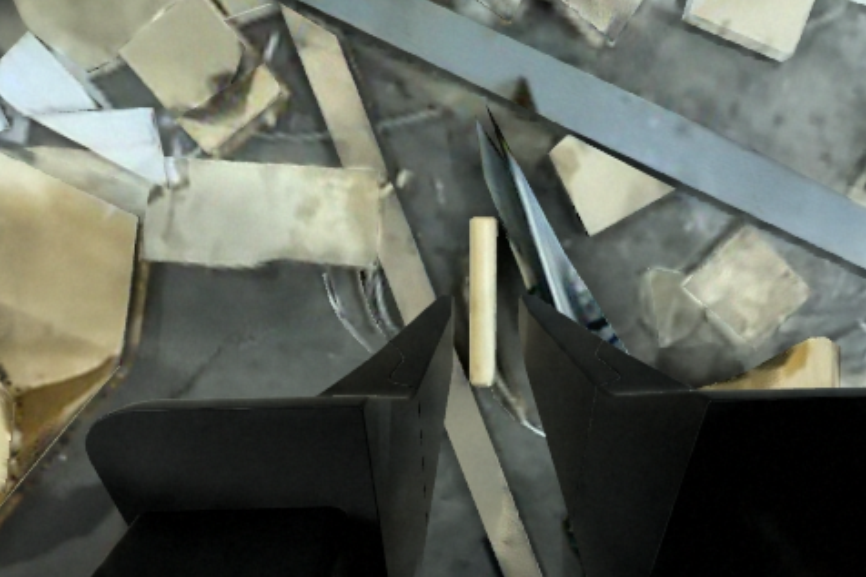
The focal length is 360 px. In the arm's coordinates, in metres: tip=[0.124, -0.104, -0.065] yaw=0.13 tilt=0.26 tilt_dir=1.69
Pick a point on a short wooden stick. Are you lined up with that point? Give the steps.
Short wooden stick: at (488, 308)
Going straight down, the gripper lands at: (480, 289)
Offset right in the image ≈ 0.003 m
Offset up in the image ≈ -0.008 m
Image right, in the arm's axes = (cos(yaw), sin(yaw)) = (cos(0.13), sin(0.13)) = (0.992, 0.130)
Image up, in the arm's axes = (-sin(yaw), cos(yaw)) = (-0.130, 0.992)
Move = offset right × image right + offset up × image up = 0.003 × (0.992, 0.130) + (-0.008) × (-0.130, 0.992) = (0.004, -0.008) m
Target = tip + move = (0.124, -0.104) + (0.004, -0.008) = (0.128, -0.112) m
Distance to move = √(0.004² + (-0.008)²) = 0.009 m
Lined up (within 0.02 m)? 0.009 < 0.02, so yes
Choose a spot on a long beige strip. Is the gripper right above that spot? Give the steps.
Long beige strip: at (335, 71)
Going straight down, the gripper lands at: (480, 289)
Offset right in the image ≈ -0.055 m
Offset up in the image ≈ 0.083 m
Image right, in the arm's axes = (cos(yaw), sin(yaw)) = (cos(0.13), sin(0.13)) = (0.992, 0.130)
Image up, in the arm's axes = (-sin(yaw), cos(yaw)) = (-0.130, 0.992)
Move = offset right × image right + offset up × image up = -0.055 × (0.992, 0.130) + 0.083 × (-0.130, 0.992) = (-0.065, 0.075) m
Target = tip + move = (0.124, -0.104) + (-0.065, 0.075) = (0.059, -0.029) m
Distance to move = √((-0.065)² + 0.075²) = 0.099 m
Lined up (within 0.02 m)? 0.099 ≥ 0.02, so no
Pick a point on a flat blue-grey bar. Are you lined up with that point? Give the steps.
Flat blue-grey bar: at (846, 233)
Going straight down, the gripper lands at: (480, 289)
Offset right in the image ≈ 0.152 m
Offset up in the image ≈ 0.020 m
Image right, in the arm's axes = (cos(yaw), sin(yaw)) = (cos(0.13), sin(0.13)) = (0.992, 0.130)
Image up, in the arm's axes = (-sin(yaw), cos(yaw)) = (-0.130, 0.992)
Move = offset right × image right + offset up × image up = 0.152 × (0.992, 0.130) + 0.020 × (-0.130, 0.992) = (0.148, 0.040) m
Target = tip + move = (0.124, -0.104) + (0.148, 0.040) = (0.272, -0.064) m
Distance to move = √(0.148² + 0.040²) = 0.153 m
Lined up (within 0.02 m)? 0.153 ≥ 0.02, so no
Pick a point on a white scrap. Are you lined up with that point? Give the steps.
White scrap: at (26, 82)
Going straight down, the gripper lands at: (480, 289)
Offset right in the image ≈ -0.162 m
Offset up in the image ≈ 0.077 m
Image right, in the arm's axes = (cos(yaw), sin(yaw)) = (cos(0.13), sin(0.13)) = (0.992, 0.130)
Image up, in the arm's axes = (-sin(yaw), cos(yaw)) = (-0.130, 0.992)
Move = offset right × image right + offset up × image up = -0.162 × (0.992, 0.130) + 0.077 × (-0.130, 0.992) = (-0.171, 0.055) m
Target = tip + move = (0.124, -0.104) + (-0.171, 0.055) = (-0.047, -0.049) m
Distance to move = √((-0.171)² + 0.055²) = 0.180 m
Lined up (within 0.02 m)? 0.180 ≥ 0.02, so no
